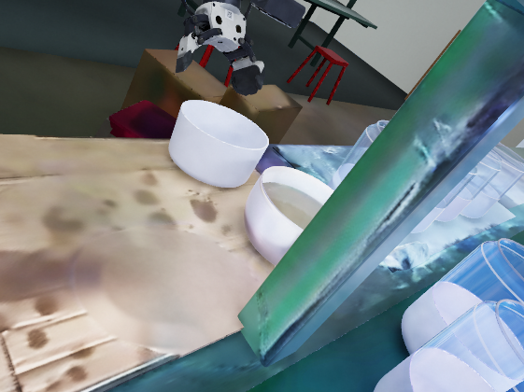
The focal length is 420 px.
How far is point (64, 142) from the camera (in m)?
0.619
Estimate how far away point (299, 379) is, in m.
0.477
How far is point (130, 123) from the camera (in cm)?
134.6
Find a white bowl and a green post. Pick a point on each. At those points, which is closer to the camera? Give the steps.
White bowl: at (217, 150), depth: about 64.5 cm
Green post: at (402, 174), depth: about 34.5 cm
Compare the depths: 34.5 < 64.5
Closer to the camera: green post
